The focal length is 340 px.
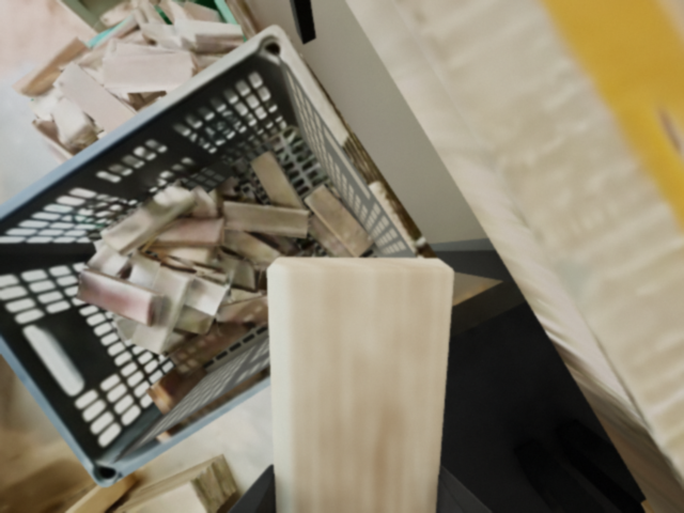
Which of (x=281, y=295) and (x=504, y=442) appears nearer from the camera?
(x=281, y=295)

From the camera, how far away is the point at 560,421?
70.3 cm

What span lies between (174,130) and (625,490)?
2.743ft

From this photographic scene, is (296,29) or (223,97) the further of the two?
(296,29)

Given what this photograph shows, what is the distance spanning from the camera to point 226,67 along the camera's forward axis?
396 millimetres

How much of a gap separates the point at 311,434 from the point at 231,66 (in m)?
0.422

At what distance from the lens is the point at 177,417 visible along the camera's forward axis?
0.449m

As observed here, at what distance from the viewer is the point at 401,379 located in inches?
3.61

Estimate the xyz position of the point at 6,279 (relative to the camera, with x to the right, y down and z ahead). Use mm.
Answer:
(-443, 30, 450)

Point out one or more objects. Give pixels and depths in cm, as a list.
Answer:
- light wooden plank [343, 449]: 9.6 cm
- wood offcut [55, 137]: 55.1 cm

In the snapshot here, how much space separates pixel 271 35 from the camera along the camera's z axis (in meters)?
0.394

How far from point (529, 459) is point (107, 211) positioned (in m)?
0.866

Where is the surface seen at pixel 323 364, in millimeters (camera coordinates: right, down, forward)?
(-5, 29, 91)

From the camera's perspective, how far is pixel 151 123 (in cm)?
39.8

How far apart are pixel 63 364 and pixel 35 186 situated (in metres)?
0.230

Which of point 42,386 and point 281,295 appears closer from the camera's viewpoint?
point 281,295

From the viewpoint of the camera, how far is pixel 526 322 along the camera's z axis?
0.701m

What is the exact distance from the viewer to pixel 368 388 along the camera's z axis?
0.302 feet
